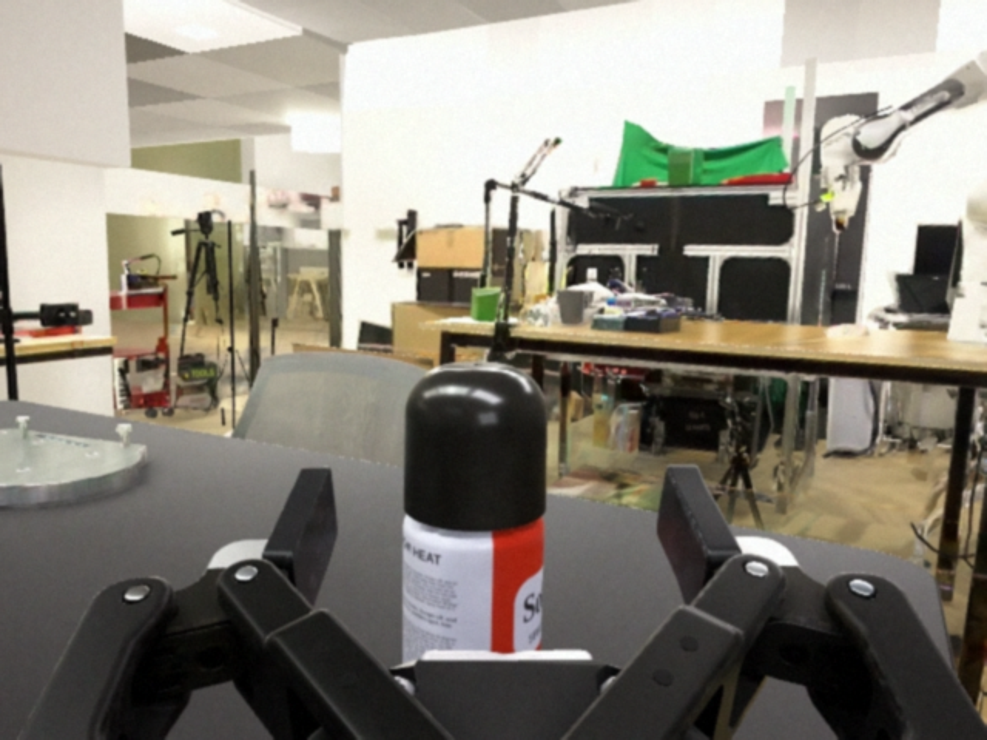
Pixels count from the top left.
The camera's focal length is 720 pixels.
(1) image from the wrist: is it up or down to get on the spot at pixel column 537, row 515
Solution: down
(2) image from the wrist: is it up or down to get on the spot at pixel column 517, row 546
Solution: down
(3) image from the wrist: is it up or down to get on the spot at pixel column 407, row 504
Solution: down
